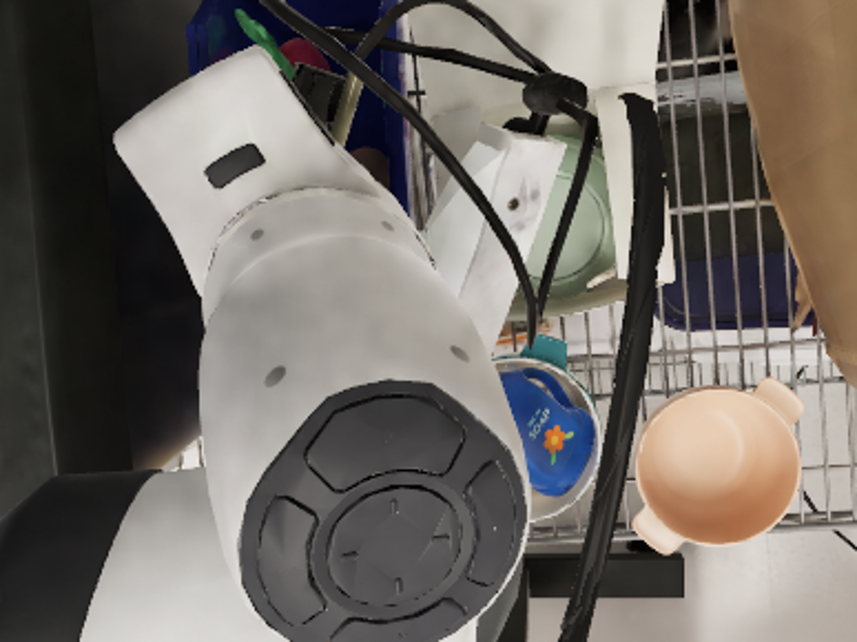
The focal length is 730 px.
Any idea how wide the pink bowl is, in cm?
About 12.2 cm
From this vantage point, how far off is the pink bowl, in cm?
About 59.1 cm
